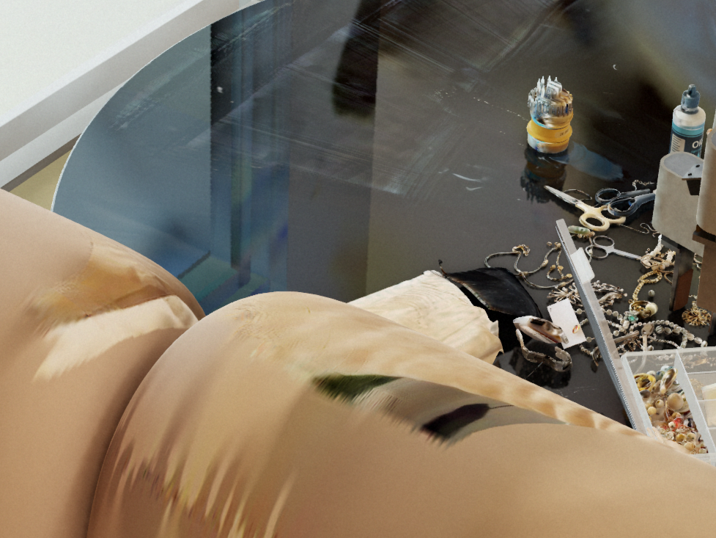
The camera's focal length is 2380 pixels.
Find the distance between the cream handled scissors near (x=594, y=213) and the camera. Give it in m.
2.81 m
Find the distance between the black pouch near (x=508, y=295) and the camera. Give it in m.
2.64 m
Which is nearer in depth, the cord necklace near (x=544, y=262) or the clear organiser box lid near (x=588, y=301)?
The clear organiser box lid
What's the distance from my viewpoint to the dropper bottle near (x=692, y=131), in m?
2.85 m
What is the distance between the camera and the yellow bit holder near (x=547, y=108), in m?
2.89 m
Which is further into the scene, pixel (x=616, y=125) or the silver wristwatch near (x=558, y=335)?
Pixel (x=616, y=125)
